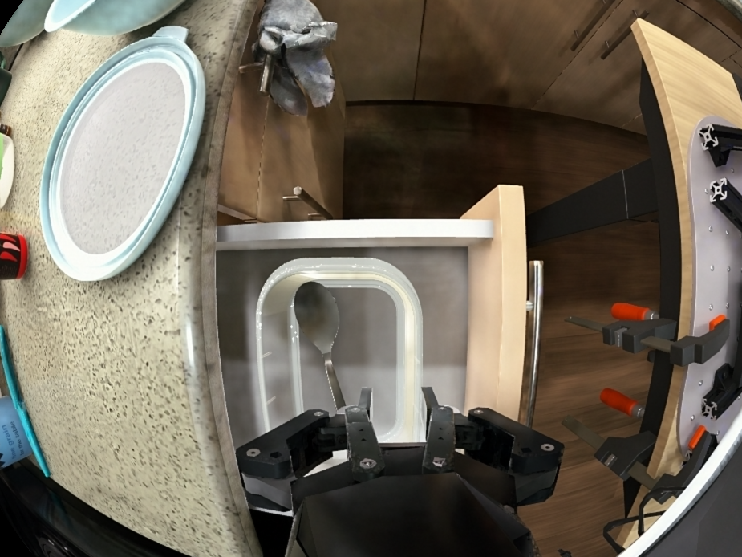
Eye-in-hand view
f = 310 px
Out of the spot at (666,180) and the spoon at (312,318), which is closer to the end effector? The spoon.
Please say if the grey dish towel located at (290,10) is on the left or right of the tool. Left.
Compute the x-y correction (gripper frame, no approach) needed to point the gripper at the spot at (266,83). Left 11.9 cm, up 26.2 cm.
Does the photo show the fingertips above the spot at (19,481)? Yes.
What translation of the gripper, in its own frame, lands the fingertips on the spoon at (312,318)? Left 7.5 cm, up 4.5 cm, forward 8.1 cm.
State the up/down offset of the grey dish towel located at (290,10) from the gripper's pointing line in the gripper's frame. Up 35.4 cm.
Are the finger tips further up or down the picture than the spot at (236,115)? Down.
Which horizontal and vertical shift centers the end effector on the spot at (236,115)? Left 15.4 cm, up 23.8 cm.
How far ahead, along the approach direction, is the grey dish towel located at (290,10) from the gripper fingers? 2.8 cm.
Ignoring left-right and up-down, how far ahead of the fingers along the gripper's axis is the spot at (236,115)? 5.2 cm.
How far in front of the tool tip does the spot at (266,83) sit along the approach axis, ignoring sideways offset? 3.8 cm.
